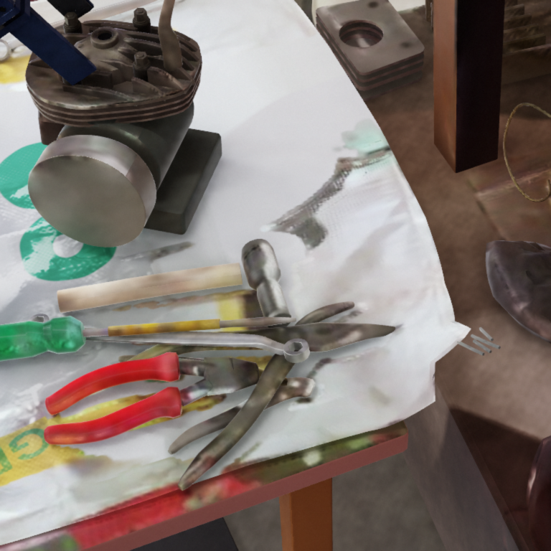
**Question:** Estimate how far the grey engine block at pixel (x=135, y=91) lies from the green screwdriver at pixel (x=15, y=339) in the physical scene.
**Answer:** 23.4 cm

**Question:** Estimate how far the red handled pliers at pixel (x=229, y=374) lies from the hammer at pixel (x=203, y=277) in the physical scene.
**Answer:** 10.7 cm

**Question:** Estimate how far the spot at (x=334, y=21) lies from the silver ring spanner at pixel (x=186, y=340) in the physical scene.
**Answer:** 53.9 cm

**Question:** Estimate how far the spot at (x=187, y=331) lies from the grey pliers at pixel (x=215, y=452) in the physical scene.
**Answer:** 11.9 cm

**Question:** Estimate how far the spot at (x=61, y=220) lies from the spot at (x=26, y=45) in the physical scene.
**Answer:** 16.8 cm

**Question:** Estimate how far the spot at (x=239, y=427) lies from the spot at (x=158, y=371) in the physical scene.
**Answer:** 8.3 cm

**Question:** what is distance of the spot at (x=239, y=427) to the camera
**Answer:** 102.6 cm

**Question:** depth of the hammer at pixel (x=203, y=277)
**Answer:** 112.2 cm

